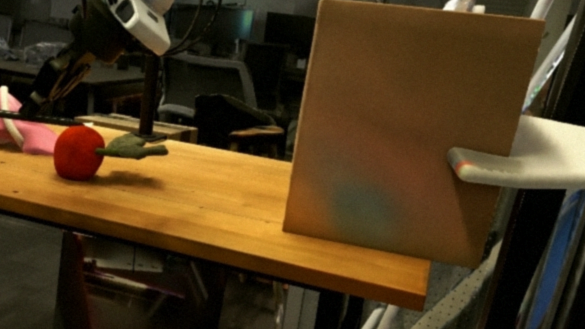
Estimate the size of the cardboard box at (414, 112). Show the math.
Real size ≈ 31.0 cm
Endpoints: (390, 252), (432, 8)
Size in the image = √((432 - 390)² + (252 - 8)²) = 248 px
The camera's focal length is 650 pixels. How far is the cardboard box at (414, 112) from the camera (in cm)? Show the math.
Depth = focal length · real size / size in the image = 650 · 31.0 / 248 = 81.2 cm
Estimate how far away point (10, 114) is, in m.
0.86
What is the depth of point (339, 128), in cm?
83.6
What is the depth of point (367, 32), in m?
0.80
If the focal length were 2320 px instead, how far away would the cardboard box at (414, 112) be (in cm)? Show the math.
Depth = focal length · real size / size in the image = 2320 · 31.0 / 248 = 290.0 cm
